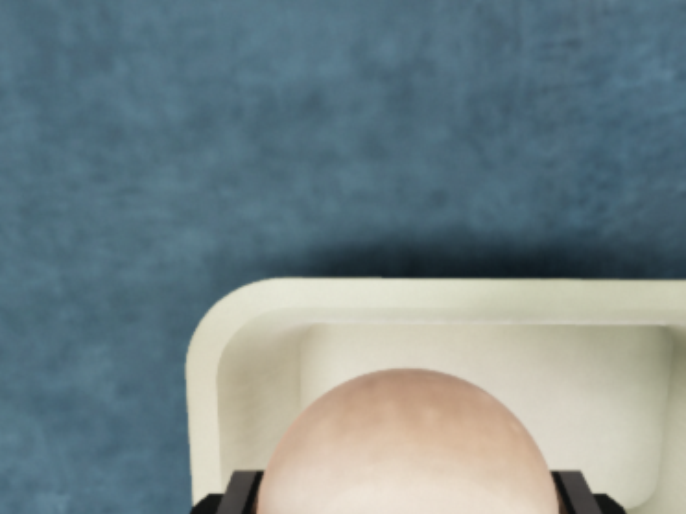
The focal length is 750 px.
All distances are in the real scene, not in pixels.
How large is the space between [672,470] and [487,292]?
0.114 m

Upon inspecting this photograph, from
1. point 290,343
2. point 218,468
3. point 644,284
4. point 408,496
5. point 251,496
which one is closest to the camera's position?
point 408,496

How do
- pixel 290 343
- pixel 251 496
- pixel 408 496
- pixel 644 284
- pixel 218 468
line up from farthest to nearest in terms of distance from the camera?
pixel 290 343, pixel 218 468, pixel 644 284, pixel 251 496, pixel 408 496

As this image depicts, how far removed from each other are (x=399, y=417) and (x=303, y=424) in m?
0.022

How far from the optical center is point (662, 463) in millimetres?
274

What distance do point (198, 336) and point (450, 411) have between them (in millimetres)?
109

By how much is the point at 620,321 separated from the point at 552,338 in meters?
0.043

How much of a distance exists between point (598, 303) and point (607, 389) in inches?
2.59

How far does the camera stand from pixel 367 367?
27.5cm

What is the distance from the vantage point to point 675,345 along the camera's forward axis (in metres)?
0.263

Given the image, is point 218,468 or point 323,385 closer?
point 218,468

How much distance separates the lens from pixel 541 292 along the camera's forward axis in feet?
0.723

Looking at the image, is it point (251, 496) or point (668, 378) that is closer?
point (251, 496)

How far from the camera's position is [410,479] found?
5.22 inches

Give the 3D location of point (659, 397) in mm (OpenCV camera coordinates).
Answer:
(117, 52, 271)

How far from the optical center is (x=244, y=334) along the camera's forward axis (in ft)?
0.761

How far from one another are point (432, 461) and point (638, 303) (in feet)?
0.374

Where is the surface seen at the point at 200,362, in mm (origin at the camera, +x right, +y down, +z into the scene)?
(-43, 32, 232)

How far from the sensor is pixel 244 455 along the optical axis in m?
0.246

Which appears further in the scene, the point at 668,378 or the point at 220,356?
the point at 668,378

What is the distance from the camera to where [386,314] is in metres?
0.228

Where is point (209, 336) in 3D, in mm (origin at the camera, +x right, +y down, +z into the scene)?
(-40, 24, 230)

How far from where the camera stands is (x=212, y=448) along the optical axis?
239 mm
